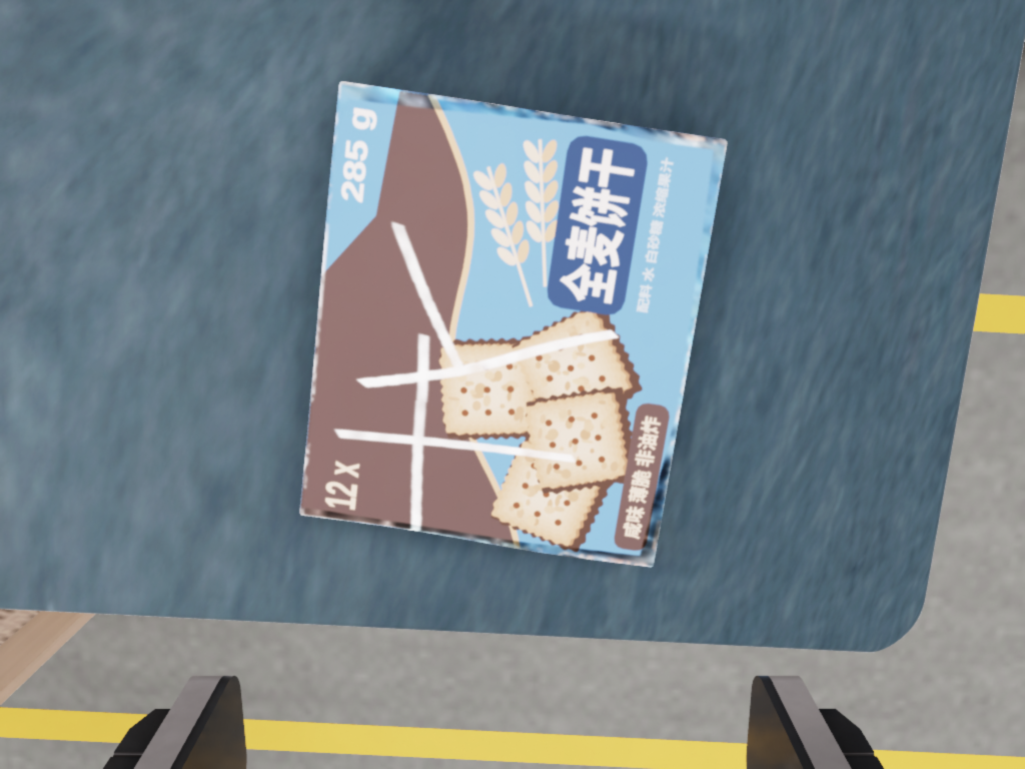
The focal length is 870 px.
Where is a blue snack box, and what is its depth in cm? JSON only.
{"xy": [431, 371], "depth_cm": 33.1}
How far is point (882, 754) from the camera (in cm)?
124.5
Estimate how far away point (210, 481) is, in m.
0.39
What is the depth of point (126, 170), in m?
0.36
